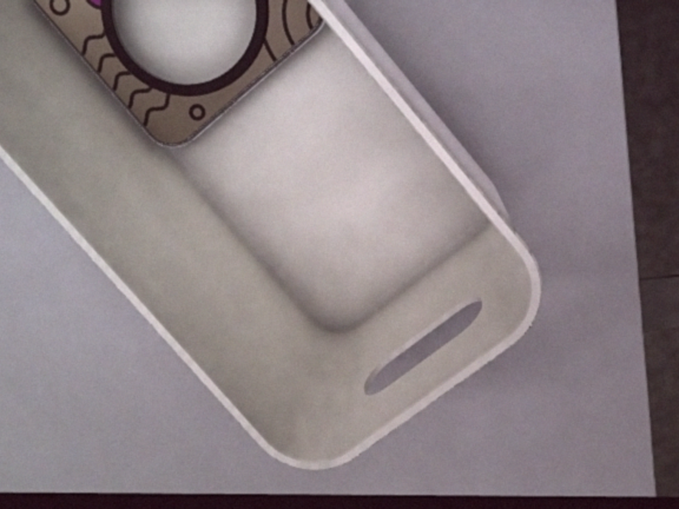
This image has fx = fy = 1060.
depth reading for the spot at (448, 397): 15.4 inches
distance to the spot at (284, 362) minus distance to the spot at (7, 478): -3.1 inches
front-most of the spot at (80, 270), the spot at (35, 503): The spot at (35, 503)
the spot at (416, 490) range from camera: 15.9 inches
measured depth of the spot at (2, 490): 16.7 inches
